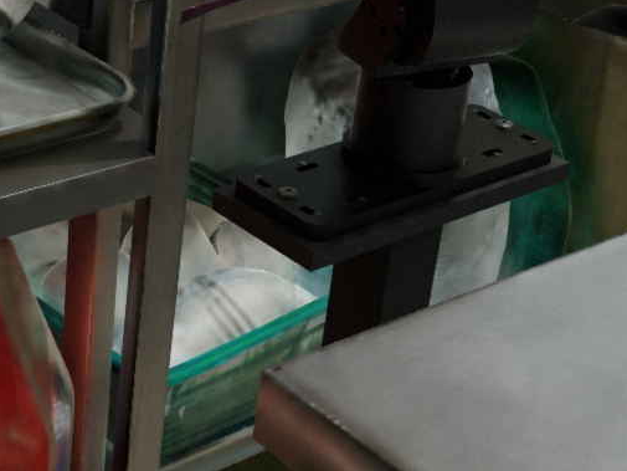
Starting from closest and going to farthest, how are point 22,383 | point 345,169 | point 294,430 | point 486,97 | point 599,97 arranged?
1. point 294,430
2. point 345,169
3. point 22,383
4. point 486,97
5. point 599,97

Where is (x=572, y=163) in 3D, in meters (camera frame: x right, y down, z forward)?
(0.314, -0.087, 2.189)

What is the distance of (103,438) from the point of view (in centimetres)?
172.5

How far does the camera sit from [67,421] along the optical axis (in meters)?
1.577

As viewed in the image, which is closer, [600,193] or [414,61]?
[414,61]

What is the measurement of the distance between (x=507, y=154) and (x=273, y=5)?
622 mm

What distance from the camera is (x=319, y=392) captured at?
0.821m

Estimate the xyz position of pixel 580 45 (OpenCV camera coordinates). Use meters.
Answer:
(0.312, -0.222, 2.117)

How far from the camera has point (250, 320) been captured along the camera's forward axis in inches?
71.19

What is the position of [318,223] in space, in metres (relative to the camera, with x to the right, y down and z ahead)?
(0.003, -0.006, 0.943)

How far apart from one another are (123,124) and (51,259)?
450mm

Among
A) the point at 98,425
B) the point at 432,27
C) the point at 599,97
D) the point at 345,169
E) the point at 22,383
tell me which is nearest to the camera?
the point at 432,27

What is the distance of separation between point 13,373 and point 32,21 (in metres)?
0.296

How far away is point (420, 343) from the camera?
86.9 centimetres

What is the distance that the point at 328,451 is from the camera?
809 millimetres

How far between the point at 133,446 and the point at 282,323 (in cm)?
29.8

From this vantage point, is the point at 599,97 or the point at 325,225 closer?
the point at 325,225

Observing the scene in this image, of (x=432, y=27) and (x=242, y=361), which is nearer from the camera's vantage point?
(x=432, y=27)

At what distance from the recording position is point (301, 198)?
96.6 cm

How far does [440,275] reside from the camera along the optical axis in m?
2.003

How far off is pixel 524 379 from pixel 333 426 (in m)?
0.105

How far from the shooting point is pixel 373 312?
104.1 cm

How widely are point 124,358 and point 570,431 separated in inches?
29.22
